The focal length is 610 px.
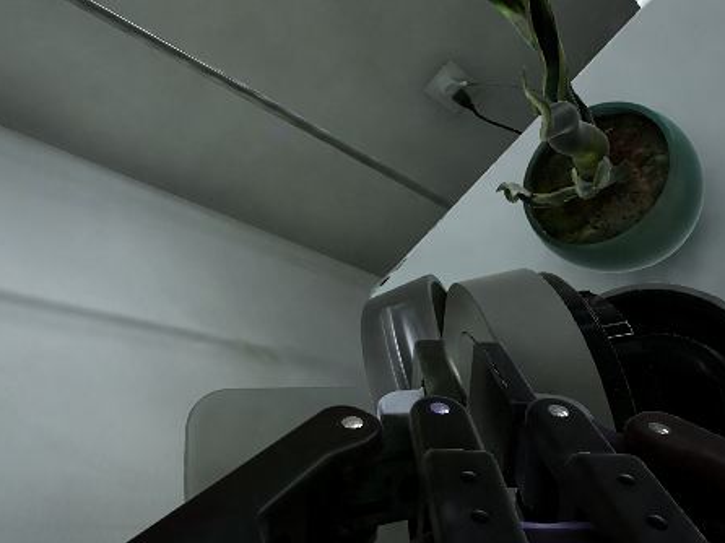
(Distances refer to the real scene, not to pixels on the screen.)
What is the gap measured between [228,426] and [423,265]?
19.62 inches

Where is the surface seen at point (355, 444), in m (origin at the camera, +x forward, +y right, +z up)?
(0.112, -0.001, -0.032)

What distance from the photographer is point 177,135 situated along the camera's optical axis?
3.204ft

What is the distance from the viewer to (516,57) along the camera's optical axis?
1109 mm

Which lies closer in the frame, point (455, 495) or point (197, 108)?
point (455, 495)

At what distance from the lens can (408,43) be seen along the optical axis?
1.009 m

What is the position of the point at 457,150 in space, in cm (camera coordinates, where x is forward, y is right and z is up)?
(121.9, 19.0, 24.3)

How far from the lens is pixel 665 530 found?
8.5cm

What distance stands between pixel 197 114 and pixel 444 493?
957 millimetres

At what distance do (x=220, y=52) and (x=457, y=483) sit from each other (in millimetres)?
917

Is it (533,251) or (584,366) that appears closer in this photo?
(584,366)

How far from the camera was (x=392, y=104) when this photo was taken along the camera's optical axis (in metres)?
1.085

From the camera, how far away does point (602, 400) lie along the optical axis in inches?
7.14

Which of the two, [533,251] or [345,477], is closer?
[345,477]

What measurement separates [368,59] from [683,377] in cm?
81.7

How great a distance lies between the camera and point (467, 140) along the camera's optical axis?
1210mm

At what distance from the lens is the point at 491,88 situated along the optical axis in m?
1.139
